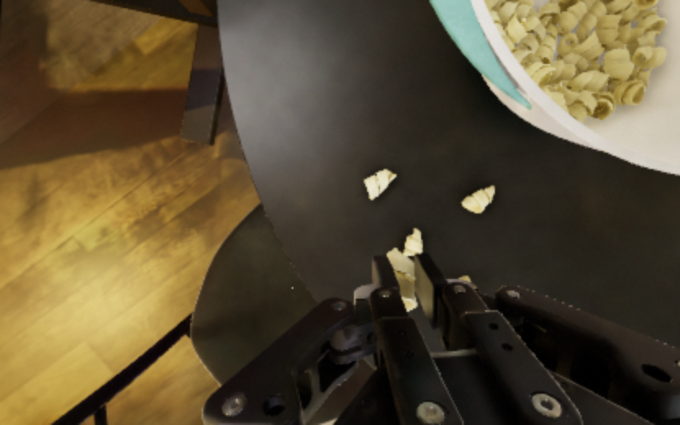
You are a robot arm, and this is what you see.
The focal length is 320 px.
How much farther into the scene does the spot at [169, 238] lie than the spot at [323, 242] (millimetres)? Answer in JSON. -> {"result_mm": 792}
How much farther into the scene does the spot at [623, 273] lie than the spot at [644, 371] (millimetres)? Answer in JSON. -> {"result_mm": 248}
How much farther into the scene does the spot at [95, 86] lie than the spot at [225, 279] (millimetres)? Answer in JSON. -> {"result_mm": 457}
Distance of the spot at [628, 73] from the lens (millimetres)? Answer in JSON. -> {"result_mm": 270}
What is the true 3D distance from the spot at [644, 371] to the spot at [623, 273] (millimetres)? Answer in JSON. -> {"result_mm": 336}
